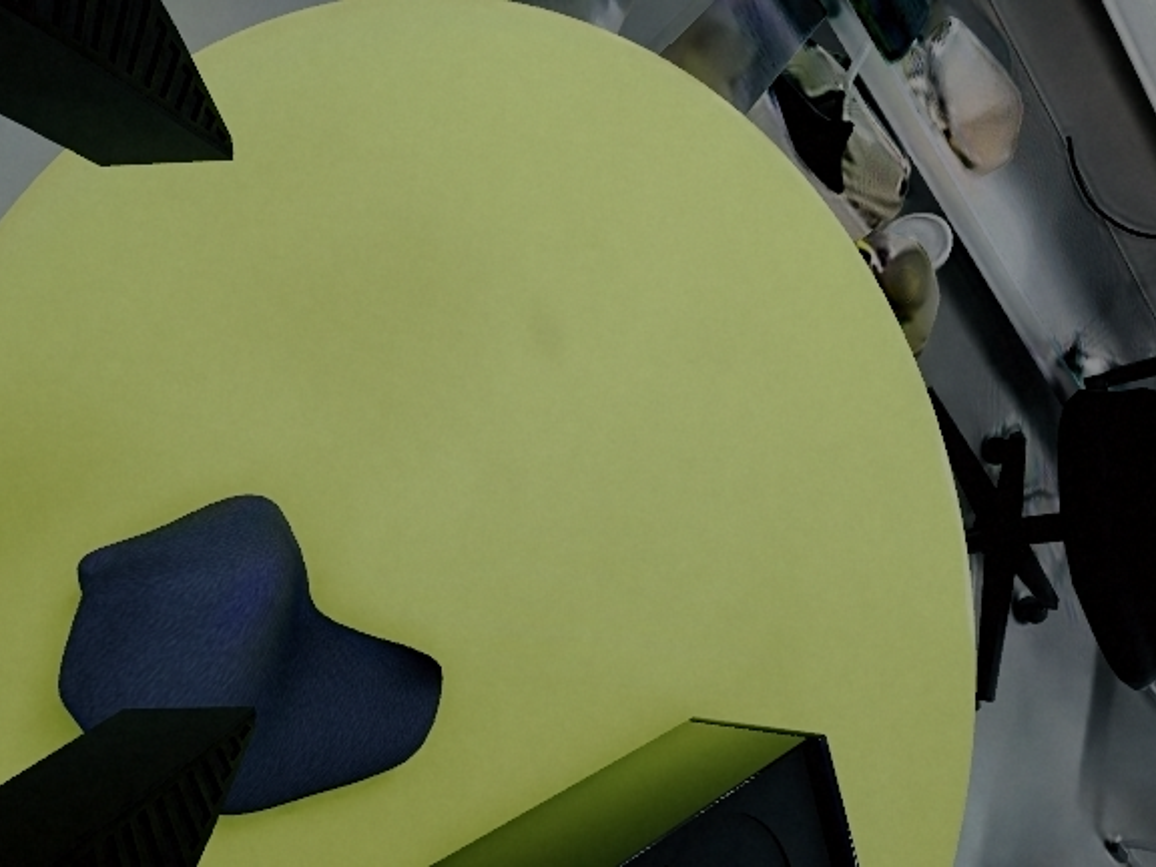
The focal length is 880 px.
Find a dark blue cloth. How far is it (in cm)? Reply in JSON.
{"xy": [163, 623], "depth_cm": 25.3}
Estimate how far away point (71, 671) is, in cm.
25.3
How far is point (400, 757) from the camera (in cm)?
32.4
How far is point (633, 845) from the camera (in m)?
0.322
